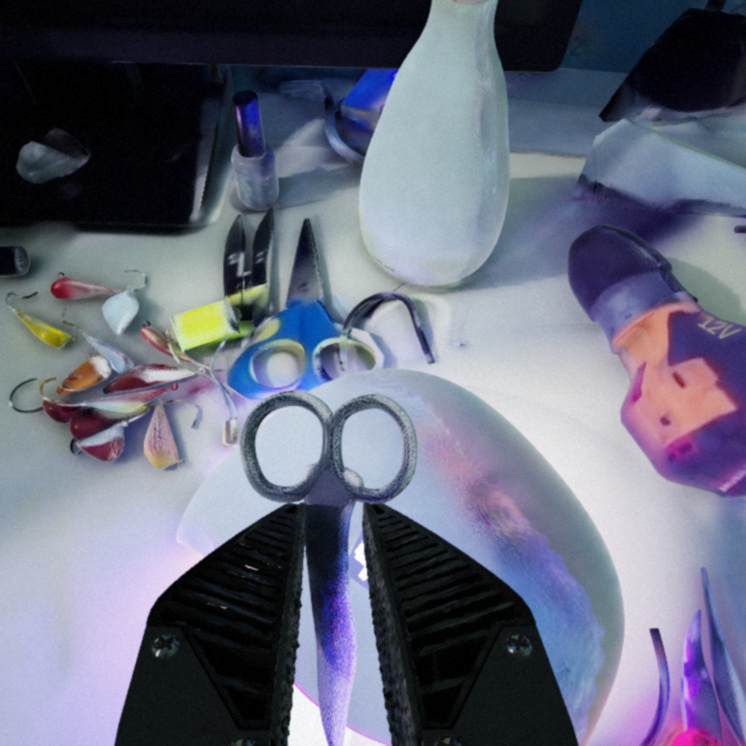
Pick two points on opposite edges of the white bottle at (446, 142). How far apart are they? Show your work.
Actual span ≈ 7.0 cm
Opposite edges: (370, 142), (508, 142)
Apparent span = 508 - 370 = 138 px
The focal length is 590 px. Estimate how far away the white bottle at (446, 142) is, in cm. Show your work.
Distance from the camera = focal length × actual span / apparent span = 590 × 7.0 / 138 = 29.9 cm
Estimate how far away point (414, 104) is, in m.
0.272
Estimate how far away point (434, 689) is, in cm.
9.8
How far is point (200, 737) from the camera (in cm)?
9.1
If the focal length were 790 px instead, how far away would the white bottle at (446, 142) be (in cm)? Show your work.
Distance from the camera = focal length × actual span / apparent span = 790 × 7.0 / 138 = 40.1 cm
